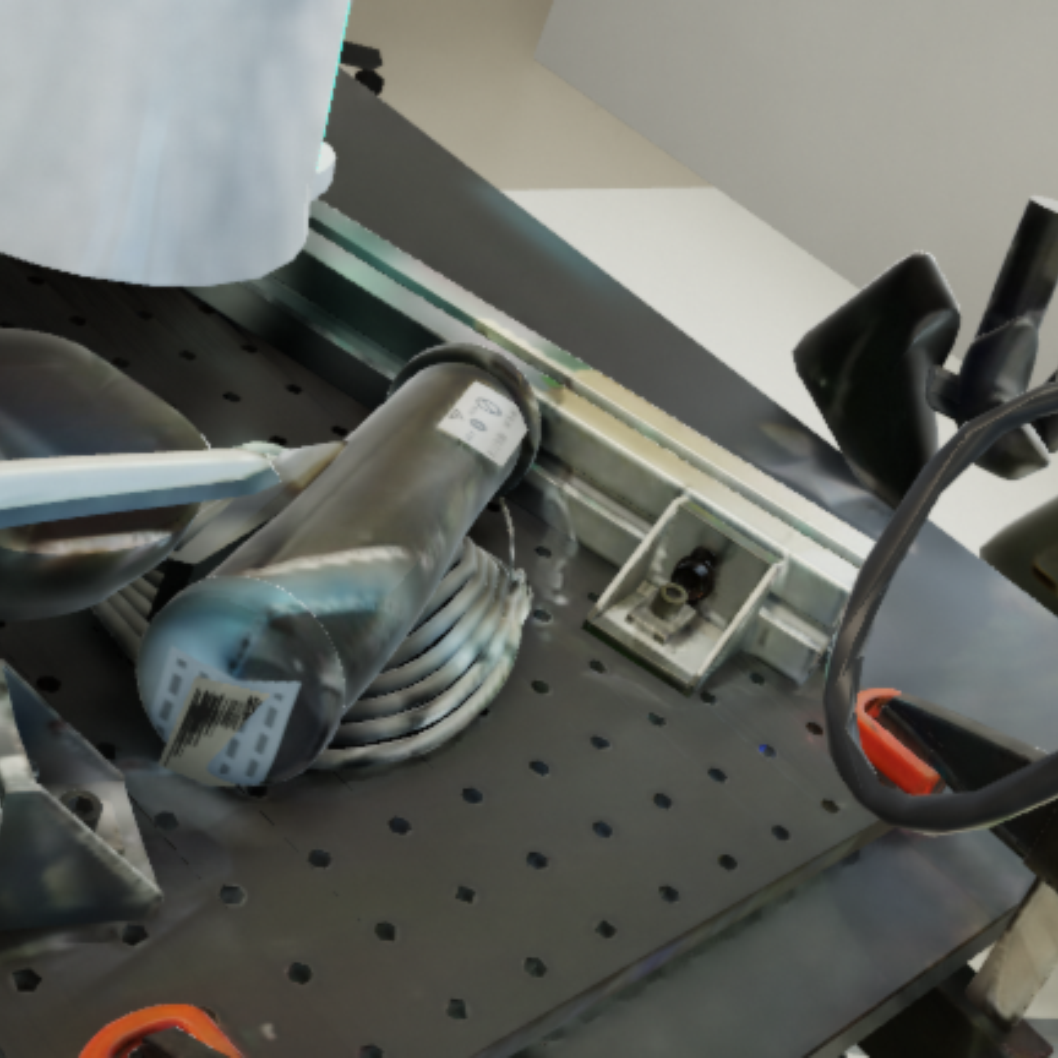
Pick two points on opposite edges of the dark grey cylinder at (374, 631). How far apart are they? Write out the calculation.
True size ~ 9.3 cm
Edges: (278, 445), (433, 746)
Apparent size = sqrt((433 - 278)**2 + (746 - 445)**2) = 339 px
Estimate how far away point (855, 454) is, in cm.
69.9
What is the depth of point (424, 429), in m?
0.479
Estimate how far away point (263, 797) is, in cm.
40.8
